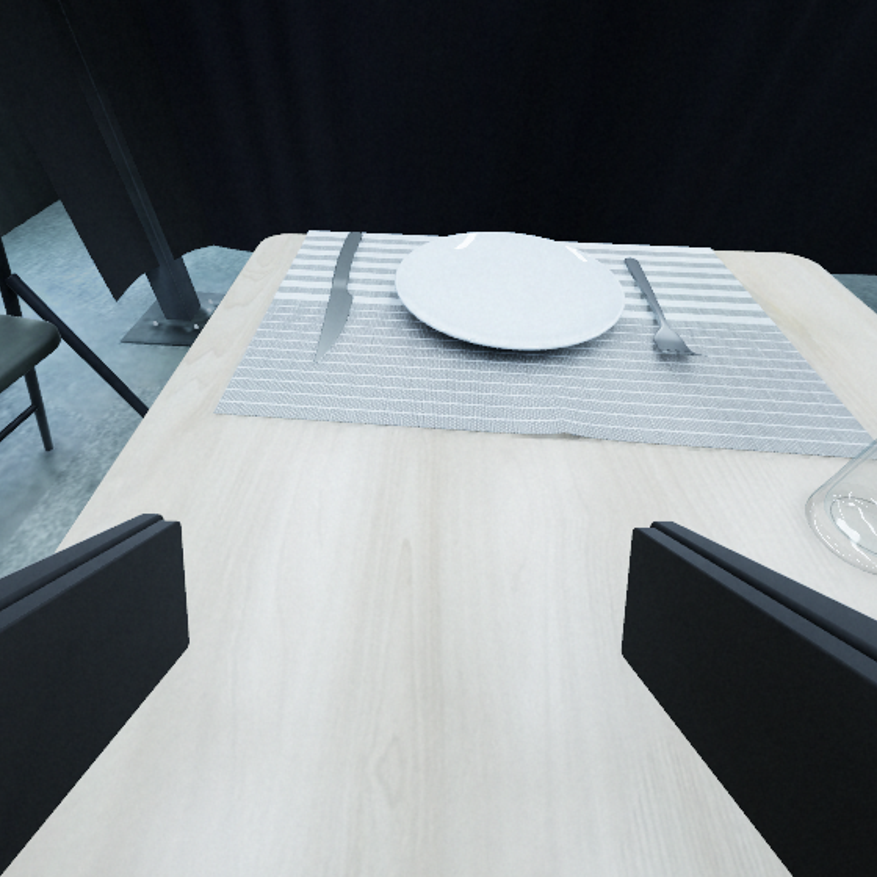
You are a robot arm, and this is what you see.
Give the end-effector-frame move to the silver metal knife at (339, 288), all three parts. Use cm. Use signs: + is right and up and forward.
[-6.5, 11.9, 35.9]
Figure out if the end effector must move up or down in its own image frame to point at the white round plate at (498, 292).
up
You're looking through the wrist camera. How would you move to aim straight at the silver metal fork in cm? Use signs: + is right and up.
[22.0, 6.7]
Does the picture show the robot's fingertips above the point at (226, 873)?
yes
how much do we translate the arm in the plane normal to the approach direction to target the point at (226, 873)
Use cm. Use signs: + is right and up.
[-6.4, -14.2]
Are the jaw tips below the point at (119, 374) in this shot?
yes
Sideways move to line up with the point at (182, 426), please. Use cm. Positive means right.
-15.6
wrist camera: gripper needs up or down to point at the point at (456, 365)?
up
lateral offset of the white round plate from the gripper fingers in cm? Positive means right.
8.4
